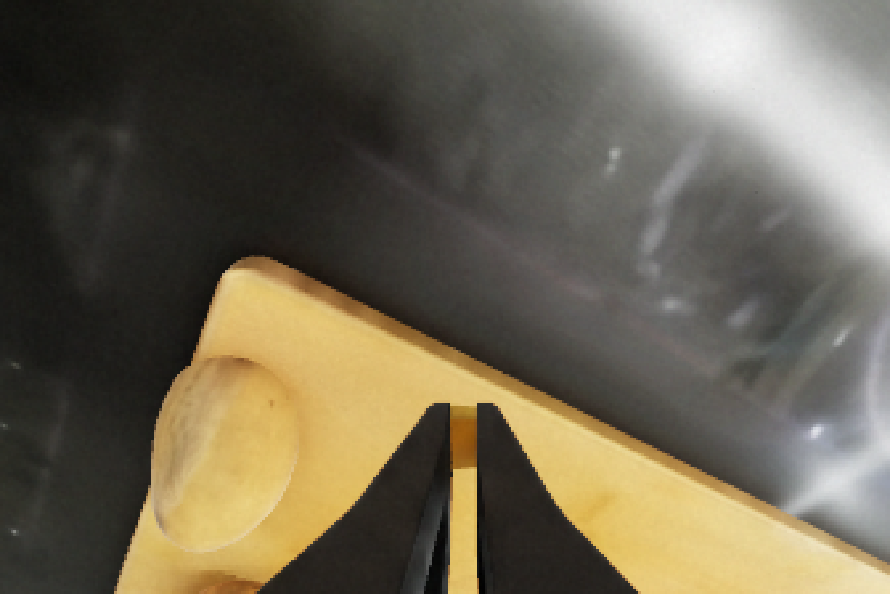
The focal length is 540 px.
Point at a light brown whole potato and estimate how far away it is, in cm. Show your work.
Location: (215, 436)
Opposite edges: (225, 355), (225, 545)
Size in pixels = 545 - 355 = 190 px
True size ≈ 6.0 cm
Depth = focal length × true size / size in pixels = 540 × 6.0 / 190 = 17.1 cm
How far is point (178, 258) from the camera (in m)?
0.162
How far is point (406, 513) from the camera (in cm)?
5.2
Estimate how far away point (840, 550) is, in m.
0.223
